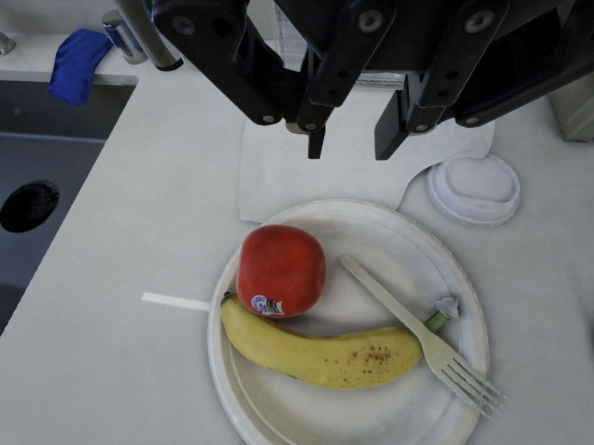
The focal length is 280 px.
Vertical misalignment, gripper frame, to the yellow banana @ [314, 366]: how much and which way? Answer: Down 14.4 cm
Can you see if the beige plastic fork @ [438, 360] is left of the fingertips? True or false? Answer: False
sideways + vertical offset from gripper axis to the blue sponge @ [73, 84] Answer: Left 35.3 cm; up 18.9 cm
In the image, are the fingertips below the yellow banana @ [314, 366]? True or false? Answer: False
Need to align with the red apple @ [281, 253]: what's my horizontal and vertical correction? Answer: Left 4.2 cm; down 6.2 cm
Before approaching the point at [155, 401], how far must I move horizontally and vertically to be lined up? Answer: Left 15.1 cm; down 18.3 cm
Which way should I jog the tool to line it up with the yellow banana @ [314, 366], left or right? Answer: Left
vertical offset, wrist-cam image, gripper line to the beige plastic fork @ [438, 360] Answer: Down 14.2 cm
